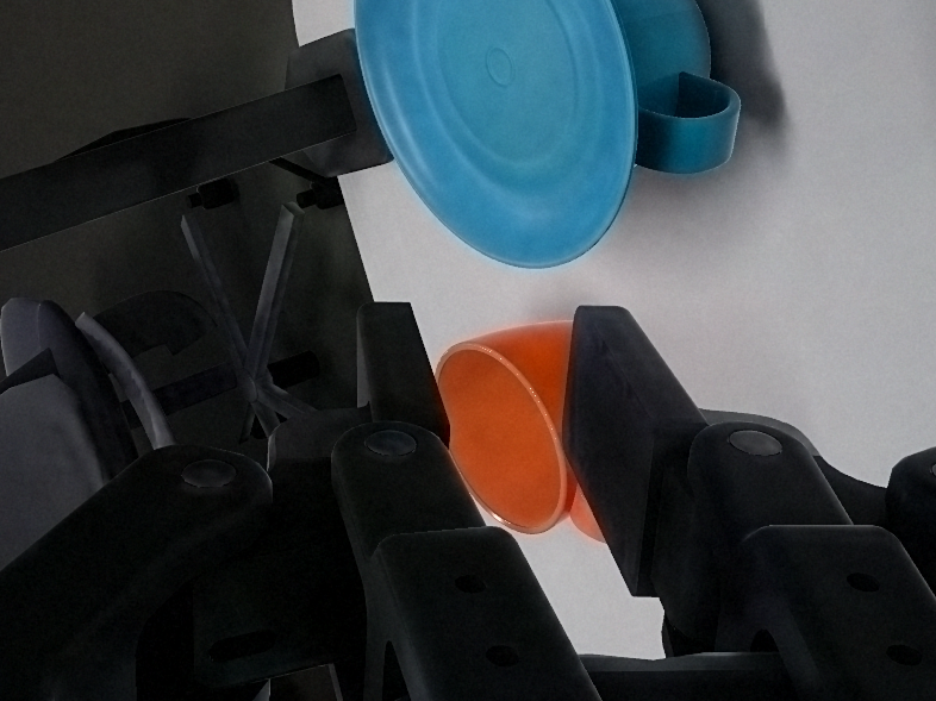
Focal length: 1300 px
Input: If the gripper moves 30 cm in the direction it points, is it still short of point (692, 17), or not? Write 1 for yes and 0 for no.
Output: 0
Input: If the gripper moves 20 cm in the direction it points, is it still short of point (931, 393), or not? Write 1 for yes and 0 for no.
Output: 0
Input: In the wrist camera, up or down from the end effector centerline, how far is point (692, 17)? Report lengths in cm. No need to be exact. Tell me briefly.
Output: Moving 2 cm up aligns it.
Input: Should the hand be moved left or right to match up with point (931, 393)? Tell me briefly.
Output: I'd say right.
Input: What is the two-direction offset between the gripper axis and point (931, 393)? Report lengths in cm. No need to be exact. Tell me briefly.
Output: You'd move 12 cm right and 6 cm down.
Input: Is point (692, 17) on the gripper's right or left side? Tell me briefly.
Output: Right for point (692, 17).
